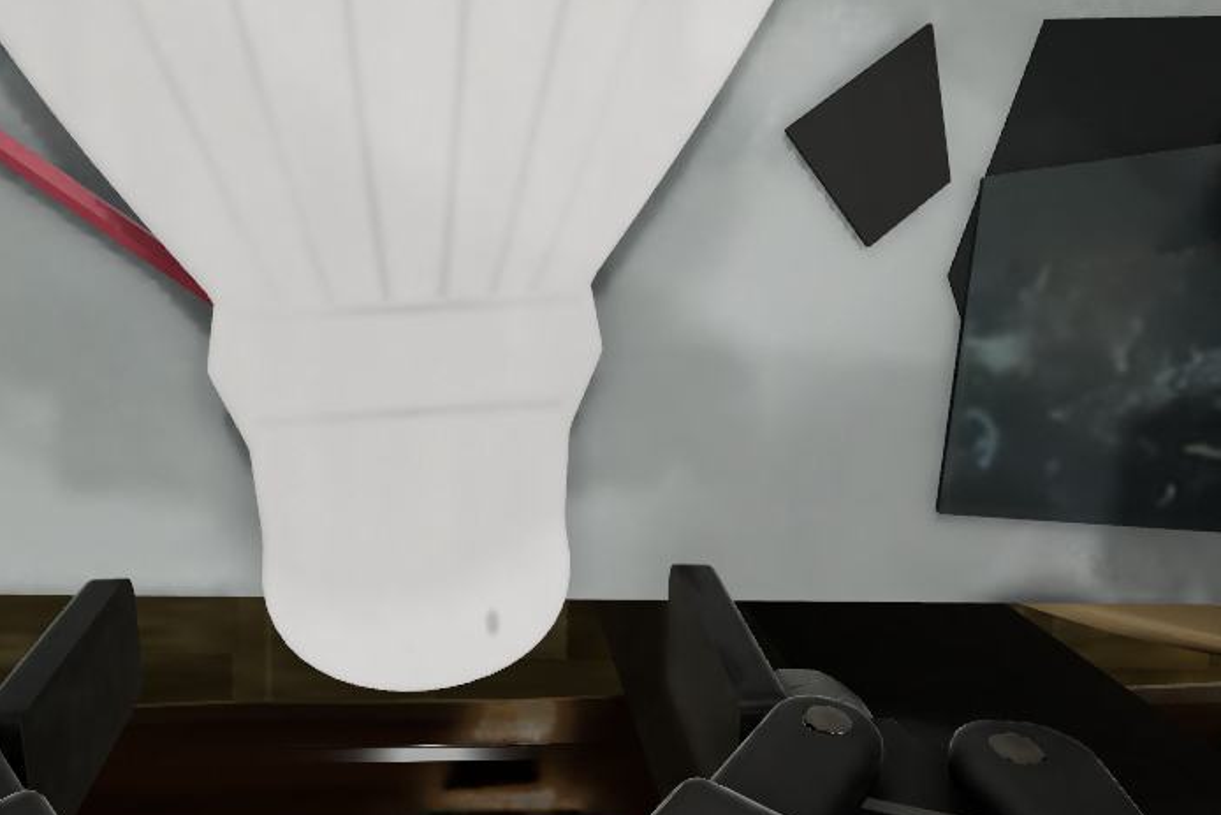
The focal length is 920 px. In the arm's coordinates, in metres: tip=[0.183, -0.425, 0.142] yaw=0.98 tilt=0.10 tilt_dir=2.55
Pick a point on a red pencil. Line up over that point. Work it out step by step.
Red pencil: pixel (64, 183)
Spot straight below the gripper: (419, 511)
Offset right in the picture ≈ -0.078 m
Offset up in the picture ≈ 0.073 m
Picture right, in the arm's axes = (cos(yaw), sin(yaw)) = (cos(0.98), sin(0.98)) = (0.557, 0.830)
Picture up, in the arm's axes = (-sin(yaw), cos(yaw)) = (-0.830, 0.557)
Move = offset right × picture right + offset up × picture up = -0.078 × (0.557, 0.830) + 0.073 × (-0.830, 0.557) = (-0.104, -0.024) m
New position = tip + move = (0.183, -0.425) + (-0.104, -0.024) = (0.079, -0.449) m
Distance to move = √((-0.104)² + (-0.024)²) = 0.107 m
Lined up already (within 0.02 m)? 0.107 ≥ 0.02, so no
